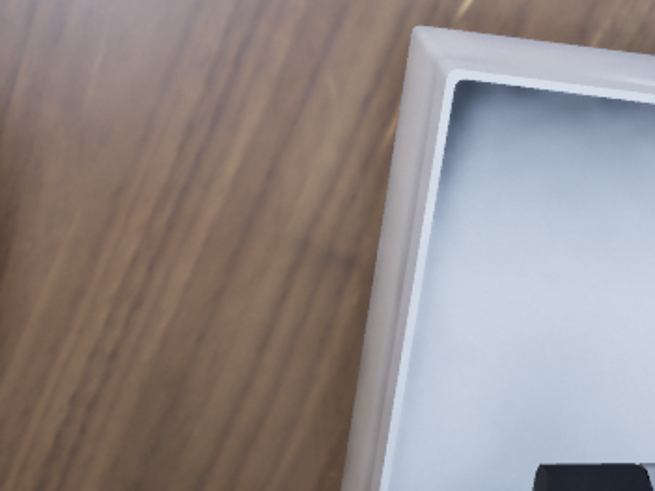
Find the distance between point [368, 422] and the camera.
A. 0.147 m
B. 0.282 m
B. 0.282 m

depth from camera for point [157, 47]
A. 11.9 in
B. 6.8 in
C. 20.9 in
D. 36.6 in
A. 11.9 in

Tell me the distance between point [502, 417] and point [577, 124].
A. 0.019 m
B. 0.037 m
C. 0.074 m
C. 0.074 m

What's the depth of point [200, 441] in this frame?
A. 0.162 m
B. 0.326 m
B. 0.326 m

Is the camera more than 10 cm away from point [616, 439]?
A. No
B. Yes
B. Yes

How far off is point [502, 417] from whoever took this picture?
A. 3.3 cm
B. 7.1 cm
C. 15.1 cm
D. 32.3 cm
D. 32.3 cm

